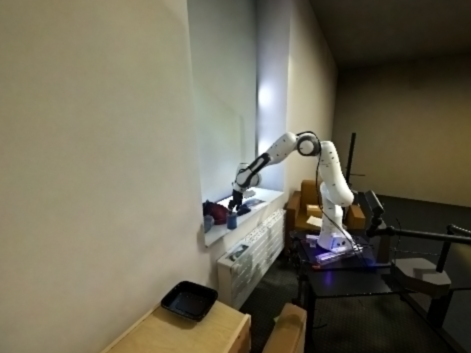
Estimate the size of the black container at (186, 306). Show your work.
True size ≈ 20.6 cm
Edge pixels: (169, 291), (210, 308)
Size in pixels = √((210 − 169)² + (308 − 291)²) = 44 px
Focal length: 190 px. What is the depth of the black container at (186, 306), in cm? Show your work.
Depth = focal length × true size ÷ size in pixels = 190 × 20.6 ÷ 44 = 89.0 cm
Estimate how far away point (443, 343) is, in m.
1.363
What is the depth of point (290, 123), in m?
2.209
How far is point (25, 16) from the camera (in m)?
0.478
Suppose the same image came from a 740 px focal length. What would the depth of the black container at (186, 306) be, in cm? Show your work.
Depth = focal length × true size ÷ size in pixels = 740 × 20.6 ÷ 44 = 346.5 cm
